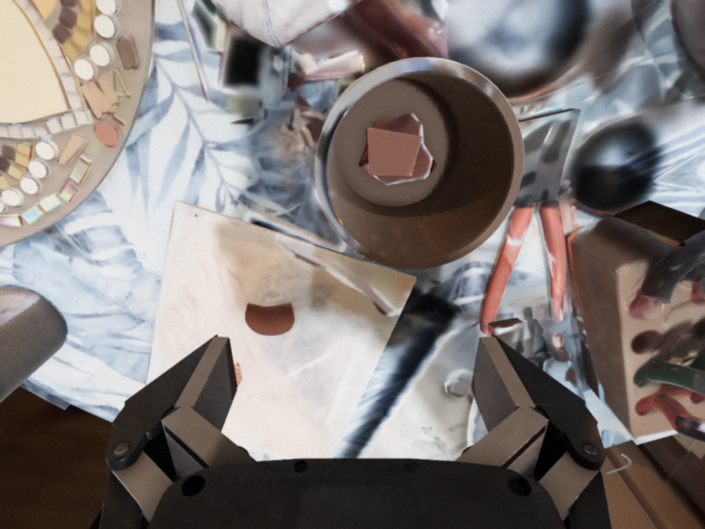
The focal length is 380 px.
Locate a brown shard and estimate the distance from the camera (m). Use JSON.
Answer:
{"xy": [423, 159], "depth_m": 0.304}

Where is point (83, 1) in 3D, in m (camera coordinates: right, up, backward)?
(-0.186, 0.182, -0.263)

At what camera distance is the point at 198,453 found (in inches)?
3.99

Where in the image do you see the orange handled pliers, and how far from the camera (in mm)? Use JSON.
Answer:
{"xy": [550, 153], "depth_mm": 291}

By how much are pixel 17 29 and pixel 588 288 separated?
47.9 centimetres

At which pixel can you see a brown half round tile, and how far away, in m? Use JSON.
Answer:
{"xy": [274, 319], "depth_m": 0.367}

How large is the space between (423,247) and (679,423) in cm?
22.2

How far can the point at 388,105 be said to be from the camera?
29.1 centimetres

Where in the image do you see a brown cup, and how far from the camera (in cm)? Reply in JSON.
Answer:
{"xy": [359, 202], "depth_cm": 29.6}

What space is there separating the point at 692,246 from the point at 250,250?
326 mm

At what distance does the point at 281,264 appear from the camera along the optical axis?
0.347 metres

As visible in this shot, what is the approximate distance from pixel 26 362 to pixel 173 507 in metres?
0.360

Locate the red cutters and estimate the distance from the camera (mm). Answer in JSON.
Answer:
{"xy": [661, 401], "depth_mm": 300}

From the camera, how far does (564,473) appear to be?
101 millimetres

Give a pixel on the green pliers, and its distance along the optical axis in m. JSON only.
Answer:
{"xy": [678, 372], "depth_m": 0.270}

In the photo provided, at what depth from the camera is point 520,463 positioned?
10.9 cm

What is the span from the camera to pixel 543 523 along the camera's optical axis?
7.2 cm

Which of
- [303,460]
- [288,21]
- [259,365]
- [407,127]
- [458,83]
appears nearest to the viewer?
[303,460]

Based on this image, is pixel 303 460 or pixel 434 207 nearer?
pixel 303 460

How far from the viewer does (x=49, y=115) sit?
292 mm

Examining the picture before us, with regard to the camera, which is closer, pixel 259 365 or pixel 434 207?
pixel 434 207

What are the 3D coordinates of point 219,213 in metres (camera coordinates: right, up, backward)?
(-0.116, 0.044, -0.331)

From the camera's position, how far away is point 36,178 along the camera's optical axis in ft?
1.037
